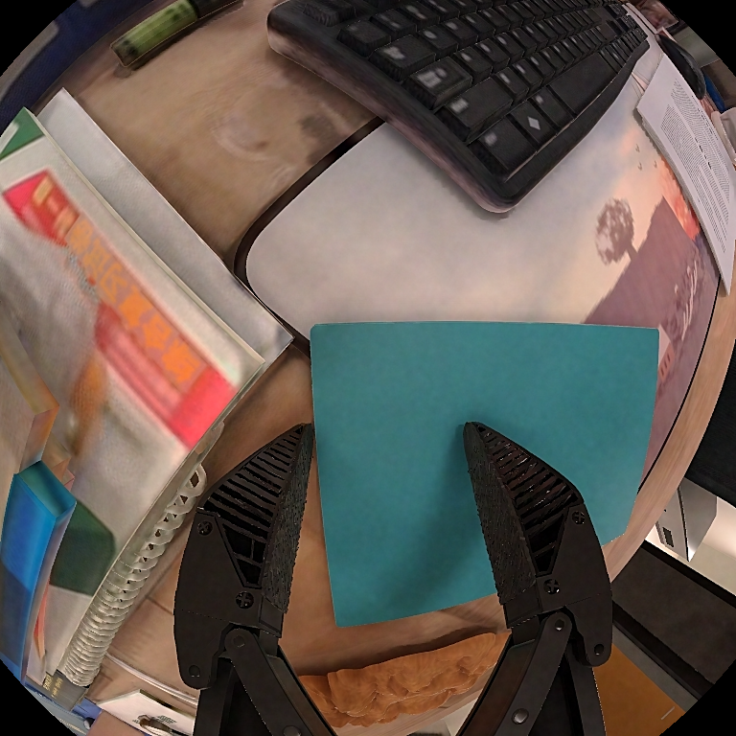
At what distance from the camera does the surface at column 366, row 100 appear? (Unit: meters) About 0.106 meters from the camera.
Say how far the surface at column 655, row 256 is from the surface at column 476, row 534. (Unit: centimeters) Looks like 21.9 centimeters.
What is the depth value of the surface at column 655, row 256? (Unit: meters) Looks like 0.154 meters.
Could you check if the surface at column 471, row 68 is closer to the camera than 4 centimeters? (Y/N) N.
